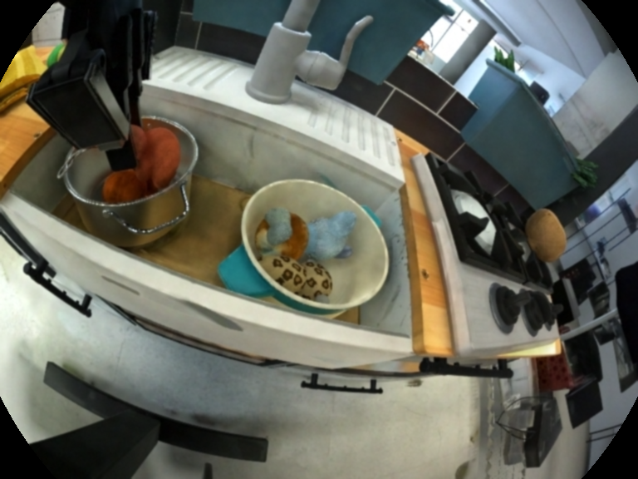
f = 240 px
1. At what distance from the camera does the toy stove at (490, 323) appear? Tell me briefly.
The camera sees the toy stove at (490, 323) at a depth of 15.8 cm.
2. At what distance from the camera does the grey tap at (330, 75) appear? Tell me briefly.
The camera sees the grey tap at (330, 75) at a depth of 18.4 cm.
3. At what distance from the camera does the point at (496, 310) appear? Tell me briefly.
The camera sees the point at (496, 310) at a depth of 16.5 cm.
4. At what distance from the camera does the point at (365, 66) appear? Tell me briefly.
The camera sees the point at (365, 66) at a depth of 20.9 cm.
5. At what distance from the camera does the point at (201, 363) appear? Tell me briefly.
The camera sees the point at (201, 363) at a depth of 53.2 cm.
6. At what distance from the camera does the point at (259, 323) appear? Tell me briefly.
The camera sees the point at (259, 323) at a depth of 12.2 cm.
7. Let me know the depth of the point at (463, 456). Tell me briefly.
Relative to the camera, the point at (463, 456) sits at a depth of 62.3 cm.
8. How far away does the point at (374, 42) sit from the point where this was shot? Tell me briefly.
The estimated depth of the point at (374, 42) from the camera is 18.4 cm.
